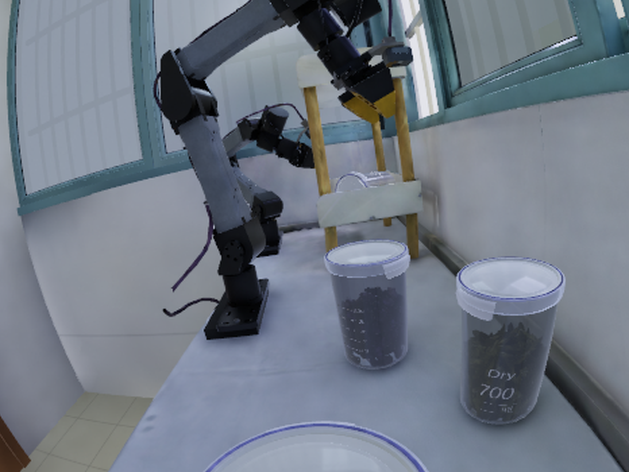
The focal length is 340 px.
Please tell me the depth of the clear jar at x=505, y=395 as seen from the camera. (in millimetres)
241
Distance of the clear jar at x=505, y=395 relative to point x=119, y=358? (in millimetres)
1774
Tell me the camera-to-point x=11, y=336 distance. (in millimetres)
1132
